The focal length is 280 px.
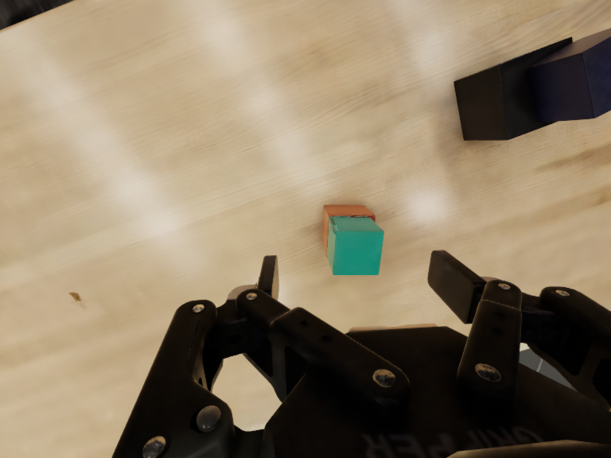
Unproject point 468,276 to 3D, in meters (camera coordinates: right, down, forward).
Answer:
(0.073, 0.021, 0.123)

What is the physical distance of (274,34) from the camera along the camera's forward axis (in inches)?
11.02

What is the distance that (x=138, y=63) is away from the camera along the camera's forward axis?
28.0 centimetres

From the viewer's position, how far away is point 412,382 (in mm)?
71

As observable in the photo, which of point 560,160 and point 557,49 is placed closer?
point 557,49

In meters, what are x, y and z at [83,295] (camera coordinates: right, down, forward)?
(-0.283, 0.085, 0.354)

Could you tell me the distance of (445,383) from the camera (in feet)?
0.231

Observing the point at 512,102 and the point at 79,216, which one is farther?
the point at 79,216

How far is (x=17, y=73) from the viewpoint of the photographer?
277mm

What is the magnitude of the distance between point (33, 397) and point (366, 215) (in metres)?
0.531

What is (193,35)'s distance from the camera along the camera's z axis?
27.6cm

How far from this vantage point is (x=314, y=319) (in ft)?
0.282

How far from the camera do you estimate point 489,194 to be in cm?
34.5

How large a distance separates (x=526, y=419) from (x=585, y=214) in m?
0.441

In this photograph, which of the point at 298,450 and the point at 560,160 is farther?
the point at 560,160

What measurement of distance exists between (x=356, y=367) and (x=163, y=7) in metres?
0.352

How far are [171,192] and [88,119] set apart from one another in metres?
0.108
